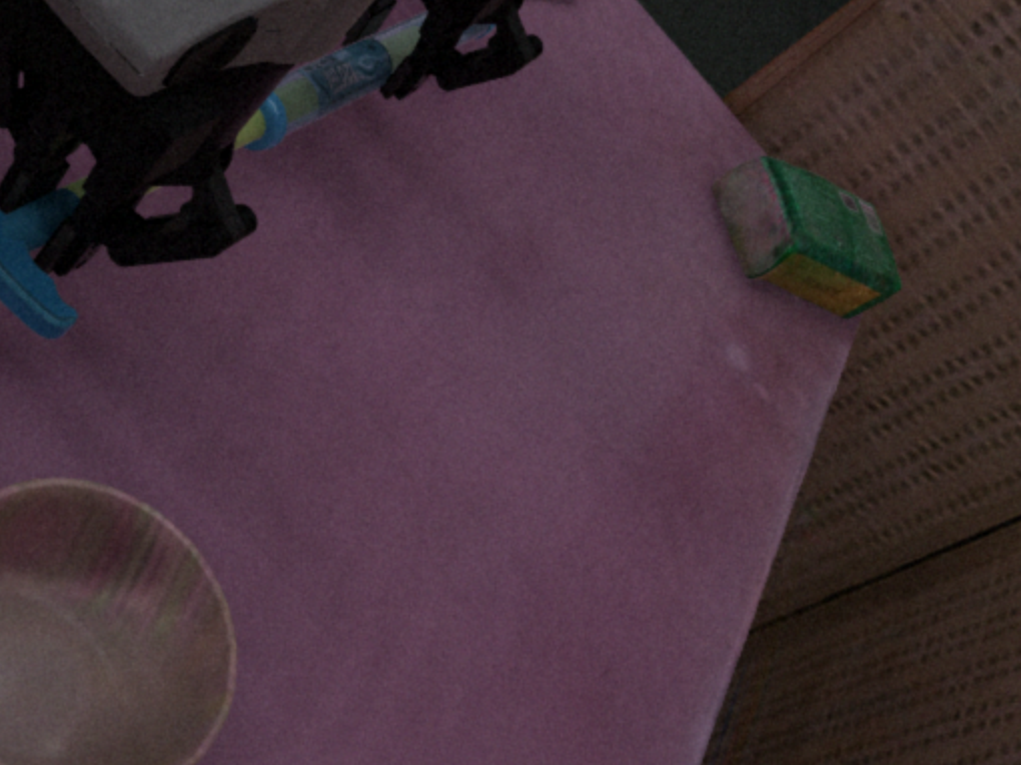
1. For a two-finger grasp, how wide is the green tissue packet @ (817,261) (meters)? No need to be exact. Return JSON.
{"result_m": 0.10}
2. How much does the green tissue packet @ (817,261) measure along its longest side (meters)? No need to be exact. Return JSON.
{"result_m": 0.17}
